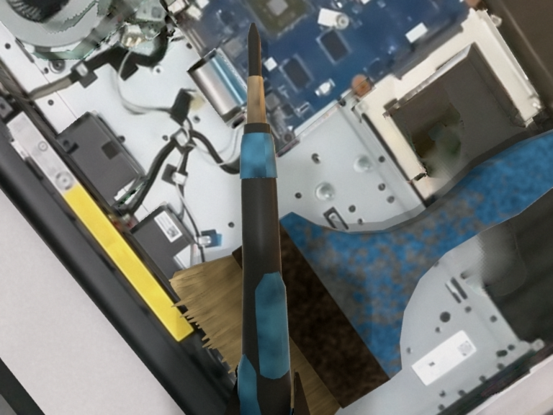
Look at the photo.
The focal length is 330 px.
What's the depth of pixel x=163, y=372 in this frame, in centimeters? 17.8 cm.
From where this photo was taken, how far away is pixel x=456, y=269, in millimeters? 184 mm.
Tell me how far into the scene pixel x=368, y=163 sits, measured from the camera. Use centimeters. 17.9 cm.
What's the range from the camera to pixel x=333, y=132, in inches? 7.0 in.
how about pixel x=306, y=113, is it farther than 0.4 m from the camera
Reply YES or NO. NO.
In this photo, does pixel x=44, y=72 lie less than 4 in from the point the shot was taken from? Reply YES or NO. NO.
